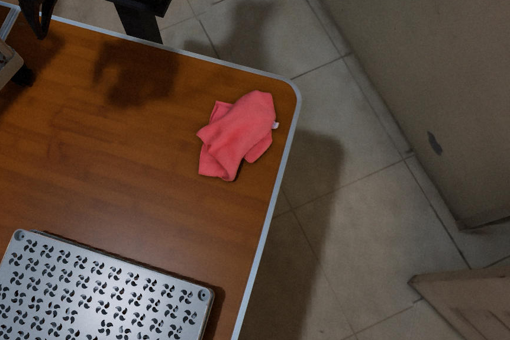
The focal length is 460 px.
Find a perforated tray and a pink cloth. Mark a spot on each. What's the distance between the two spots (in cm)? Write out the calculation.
Perforated tray: at (22, 236), depth ≈ 74.4 cm
Pink cloth: at (244, 119), depth ≈ 80.8 cm
Difference in the image plane ≈ 41.2 cm
Depth difference = 80.8 − 74.4 = 6.4 cm
Distance = √(difference in the image plane² + depth difference²) = √(41.2² + 6.4²) = 41.7 cm
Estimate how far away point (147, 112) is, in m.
0.847
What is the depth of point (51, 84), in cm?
87.6
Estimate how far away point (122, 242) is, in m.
0.773
